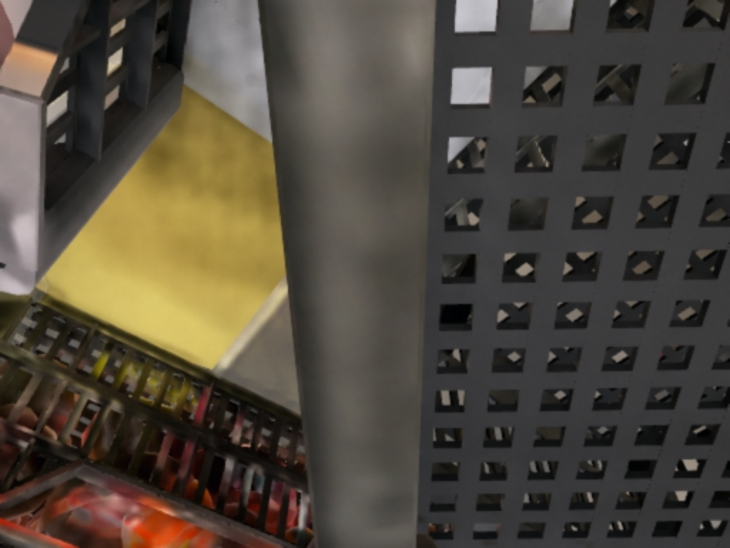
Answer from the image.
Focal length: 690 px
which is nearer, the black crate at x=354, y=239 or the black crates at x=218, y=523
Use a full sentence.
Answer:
The black crate at x=354, y=239 and the black crates at x=218, y=523 differ in depth, and the closer of them is the black crate.
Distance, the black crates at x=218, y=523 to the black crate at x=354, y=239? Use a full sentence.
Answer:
A straight line from the black crates at x=218, y=523 to the black crate at x=354, y=239 would be 34.0 cm long.
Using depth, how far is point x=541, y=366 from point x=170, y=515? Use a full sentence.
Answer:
The straight-line distance between point x=541, y=366 and point x=170, y=515 is 25.5 cm.
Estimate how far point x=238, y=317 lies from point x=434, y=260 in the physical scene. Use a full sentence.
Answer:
In the real scene, point x=434, y=260 and point x=238, y=317 are separated by 25.6 cm, point to point.
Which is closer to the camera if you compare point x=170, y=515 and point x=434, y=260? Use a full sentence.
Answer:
Of point x=170, y=515 and point x=434, y=260, the shallower in depth is point x=434, y=260.
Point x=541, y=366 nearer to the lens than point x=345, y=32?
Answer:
No
